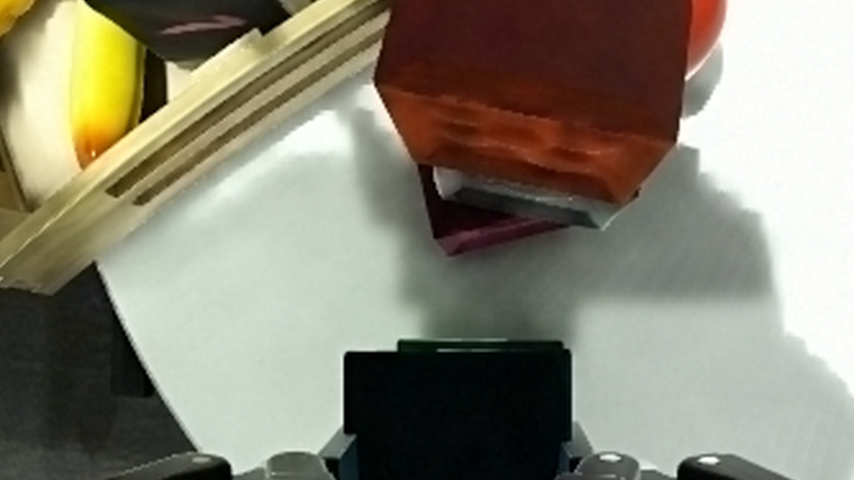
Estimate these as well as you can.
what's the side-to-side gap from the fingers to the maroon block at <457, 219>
3mm left

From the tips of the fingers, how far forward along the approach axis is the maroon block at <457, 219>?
47mm

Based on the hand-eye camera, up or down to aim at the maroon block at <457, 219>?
up

